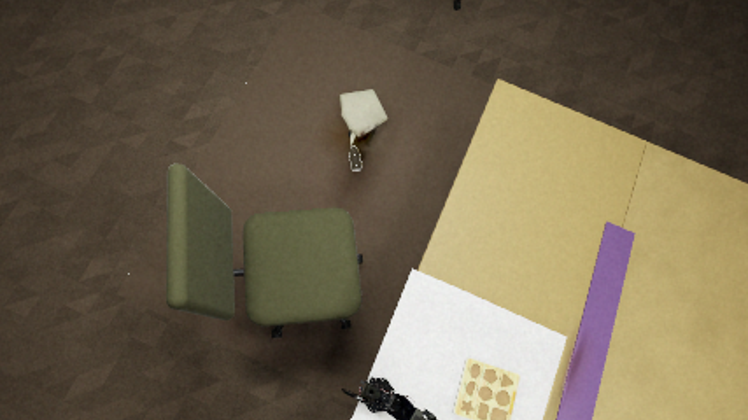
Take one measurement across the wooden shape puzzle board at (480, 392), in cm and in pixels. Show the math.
Real size: about 18.4 cm
Edges: (459, 385), (514, 403)
Apparent size = sqrt((514 - 459)^2 + (403 - 385)^2) = 58 px
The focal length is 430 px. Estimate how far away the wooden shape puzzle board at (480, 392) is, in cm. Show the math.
Depth = focal length * real size / apparent size = 430 * 18.4 / 58 = 136.4 cm
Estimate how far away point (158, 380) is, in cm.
202.7
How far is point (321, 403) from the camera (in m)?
2.046
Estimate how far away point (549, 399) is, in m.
1.397
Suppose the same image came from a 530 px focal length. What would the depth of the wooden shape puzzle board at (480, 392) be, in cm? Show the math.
Depth = focal length * real size / apparent size = 530 * 18.4 / 58 = 168.1 cm
